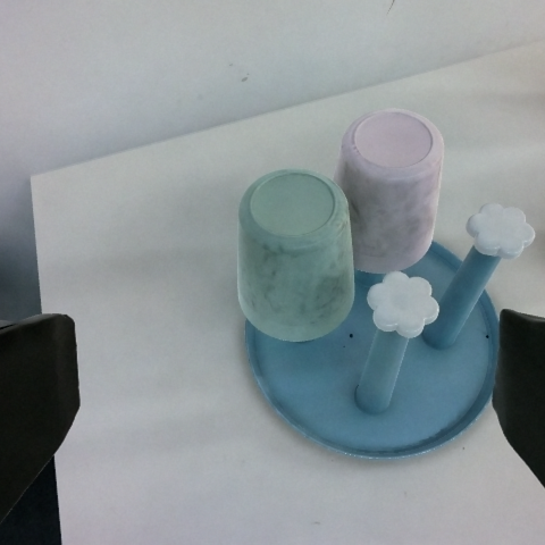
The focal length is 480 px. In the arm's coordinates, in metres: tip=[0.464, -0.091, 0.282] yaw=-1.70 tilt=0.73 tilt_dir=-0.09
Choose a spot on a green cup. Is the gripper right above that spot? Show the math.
Green cup: at (310, 261)
Spot straight below the gripper: (299, 488)
Error right in the image ≈ 0.008 m
Error up in the image ≈ 0.090 m
Image right, in the arm's axes = (cos(yaw), sin(yaw)) = (cos(-1.70), sin(-1.70)) = (-0.129, -0.992)
Image up, in the arm's axes = (-sin(yaw), cos(yaw)) = (0.992, -0.129)
Move = error right · image right + error up · image up = 0.008 · (-0.129, -0.992) + 0.090 · (0.992, -0.129) = (0.088, -0.020) m
Goal = tip + move = (0.464, -0.091) + (0.088, -0.020) = (0.552, -0.111) m
Length of the move = √(0.088² + (-0.020)²) = 0.090 m
Lined up (within 0.02 m)? 0.090 ≥ 0.02, so no
